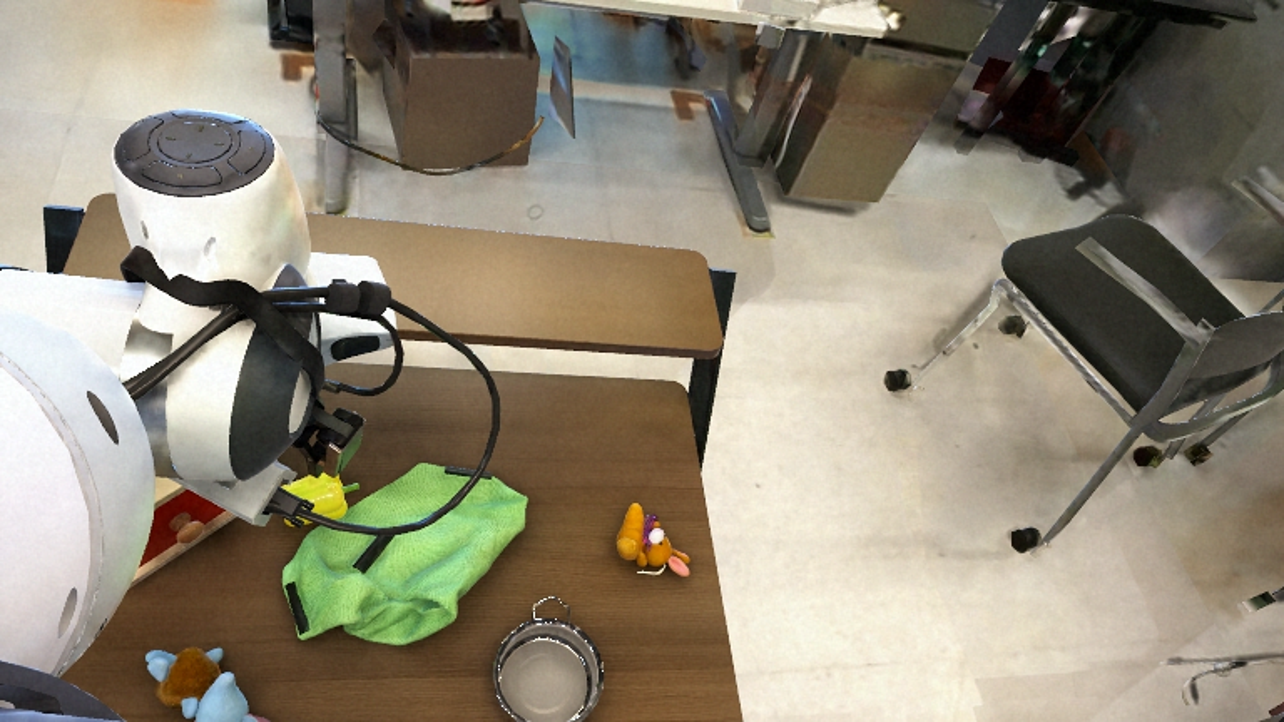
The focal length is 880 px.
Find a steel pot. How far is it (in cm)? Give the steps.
Pixel: (559, 667)
Edges: (494, 659), (601, 659)
Size in the image = 601 - 494 = 107 px
True size ≈ 9.6 cm
Distance from the camera = focal length × true size / size in the image = 880 × 9.6 / 107 = 79.0 cm
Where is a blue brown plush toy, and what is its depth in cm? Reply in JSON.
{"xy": [204, 691], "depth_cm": 71.1}
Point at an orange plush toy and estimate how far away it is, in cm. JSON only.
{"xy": [644, 542], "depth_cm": 88.3}
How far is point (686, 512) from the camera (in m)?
0.95
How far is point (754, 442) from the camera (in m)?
1.93
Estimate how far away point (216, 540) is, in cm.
80.8
